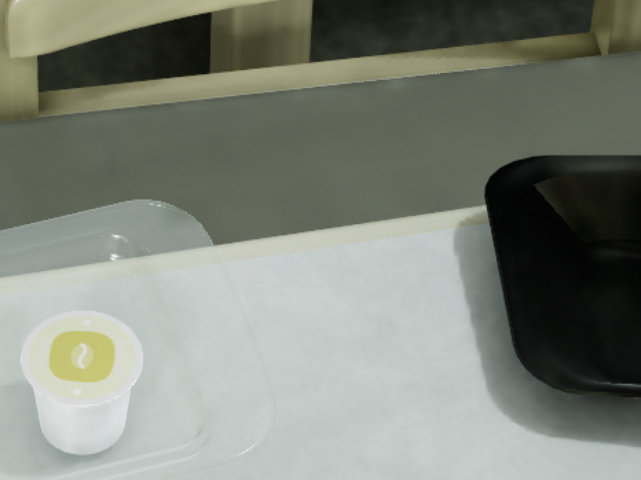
How broad is the white coffee pod seen at (85, 378)? (Unit: m) Digits only.
0.05
depth of the white coffee pod seen at (85, 378)
(Unit: m) Digits only.
1.74
